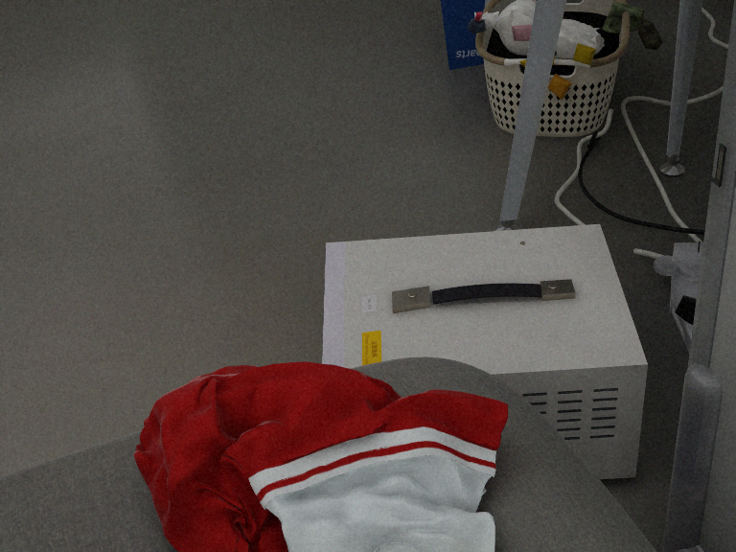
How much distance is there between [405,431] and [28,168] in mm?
1327

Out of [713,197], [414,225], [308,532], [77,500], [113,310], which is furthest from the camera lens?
[414,225]

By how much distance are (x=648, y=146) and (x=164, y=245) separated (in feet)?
2.543

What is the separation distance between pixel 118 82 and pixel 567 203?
93.2cm

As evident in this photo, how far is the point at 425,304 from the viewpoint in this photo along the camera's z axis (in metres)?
1.121

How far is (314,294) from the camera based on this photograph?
4.729 feet

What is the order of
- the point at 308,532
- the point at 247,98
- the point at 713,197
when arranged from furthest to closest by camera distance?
the point at 247,98 > the point at 713,197 > the point at 308,532

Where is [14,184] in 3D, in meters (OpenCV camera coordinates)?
(-0.582, -0.151, 1.743)

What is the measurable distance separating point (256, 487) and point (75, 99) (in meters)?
1.529

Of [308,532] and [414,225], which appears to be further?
[414,225]

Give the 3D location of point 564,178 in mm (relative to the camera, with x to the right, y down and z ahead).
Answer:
(303, -150, 1628)

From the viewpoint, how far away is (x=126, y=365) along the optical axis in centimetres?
135.2

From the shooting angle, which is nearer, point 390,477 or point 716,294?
point 390,477

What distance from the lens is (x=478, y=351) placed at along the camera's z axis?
3.485 feet

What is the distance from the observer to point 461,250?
3.946 feet

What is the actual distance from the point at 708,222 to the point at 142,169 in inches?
44.22

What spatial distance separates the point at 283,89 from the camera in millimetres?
1946

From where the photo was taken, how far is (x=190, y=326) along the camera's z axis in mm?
1407

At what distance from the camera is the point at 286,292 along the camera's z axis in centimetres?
145.0

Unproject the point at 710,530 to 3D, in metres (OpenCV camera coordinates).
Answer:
(0.317, 0.235, 0.978)

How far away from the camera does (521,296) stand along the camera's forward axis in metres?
1.116

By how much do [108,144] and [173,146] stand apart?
11.9 cm

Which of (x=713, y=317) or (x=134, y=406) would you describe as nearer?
(x=713, y=317)
